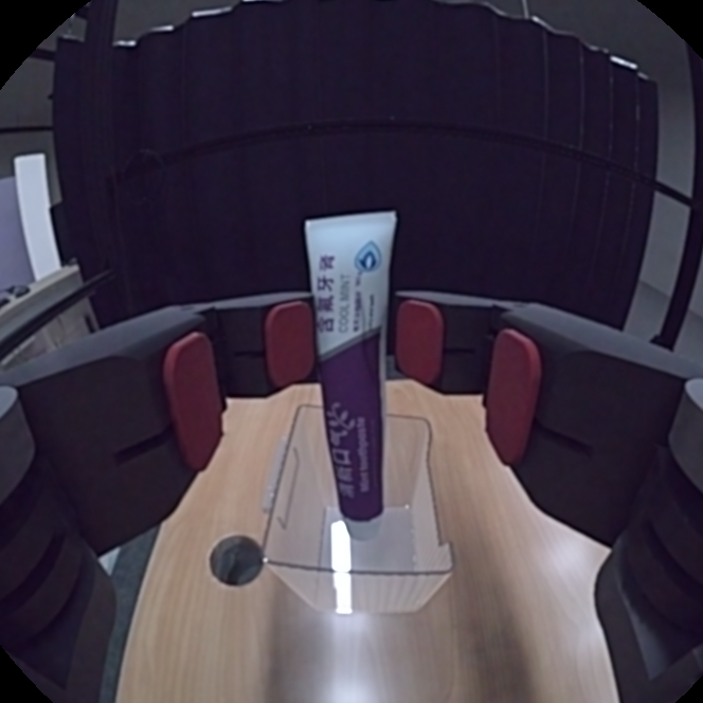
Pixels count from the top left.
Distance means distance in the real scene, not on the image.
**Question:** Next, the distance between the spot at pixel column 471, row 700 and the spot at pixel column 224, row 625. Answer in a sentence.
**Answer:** The distance is about 7.1 in.

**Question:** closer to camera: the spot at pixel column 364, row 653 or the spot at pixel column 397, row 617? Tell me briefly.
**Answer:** Looks like the spot at pixel column 364, row 653.

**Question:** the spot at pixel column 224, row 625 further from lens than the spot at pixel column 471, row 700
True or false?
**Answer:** True.

